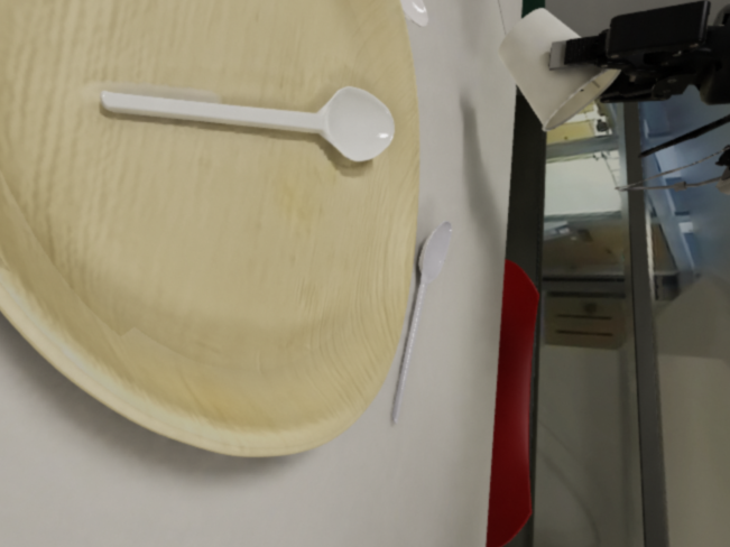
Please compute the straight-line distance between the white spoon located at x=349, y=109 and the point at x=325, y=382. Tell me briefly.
Looks like 143 millimetres.
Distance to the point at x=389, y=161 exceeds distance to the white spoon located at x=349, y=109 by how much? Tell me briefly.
Roughly 48 millimetres.
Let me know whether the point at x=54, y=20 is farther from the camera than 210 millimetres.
No
